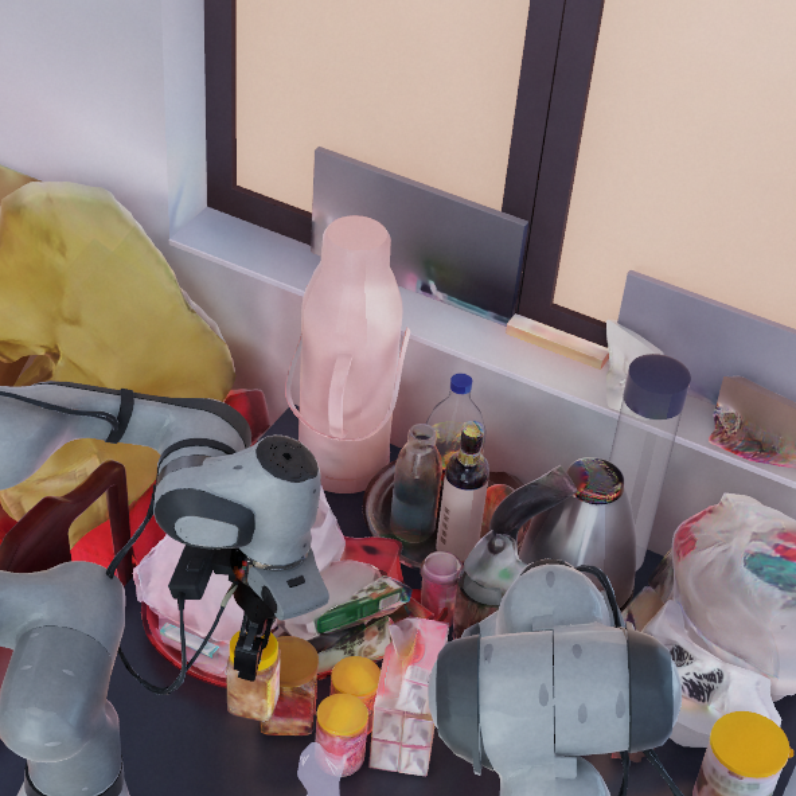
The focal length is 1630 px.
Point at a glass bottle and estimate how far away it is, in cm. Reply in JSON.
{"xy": [424, 503], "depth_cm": 240.7}
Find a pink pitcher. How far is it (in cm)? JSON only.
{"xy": [340, 422], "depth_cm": 237.1}
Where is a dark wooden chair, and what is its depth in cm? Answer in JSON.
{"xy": [47, 541], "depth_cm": 221.4}
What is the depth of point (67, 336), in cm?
237.9
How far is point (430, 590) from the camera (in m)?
2.293
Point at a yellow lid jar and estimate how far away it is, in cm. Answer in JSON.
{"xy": [264, 698], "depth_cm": 200.6}
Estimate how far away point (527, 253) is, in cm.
239.9
